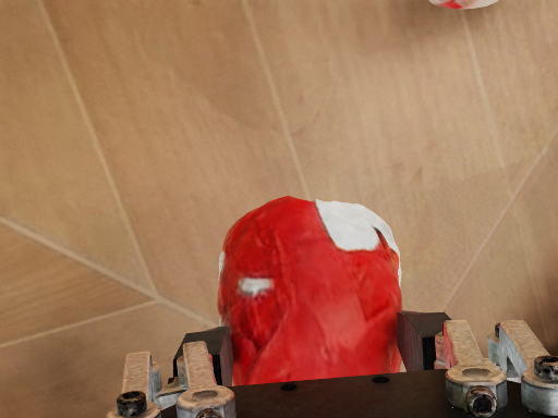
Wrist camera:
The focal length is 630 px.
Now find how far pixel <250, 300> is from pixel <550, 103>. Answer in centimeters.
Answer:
33.0cm
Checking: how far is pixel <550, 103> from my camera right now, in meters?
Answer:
0.443m
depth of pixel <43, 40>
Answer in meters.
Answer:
0.461m
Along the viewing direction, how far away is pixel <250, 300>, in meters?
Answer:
0.201m
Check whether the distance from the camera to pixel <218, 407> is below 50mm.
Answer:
Nope
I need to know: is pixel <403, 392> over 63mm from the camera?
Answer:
Yep
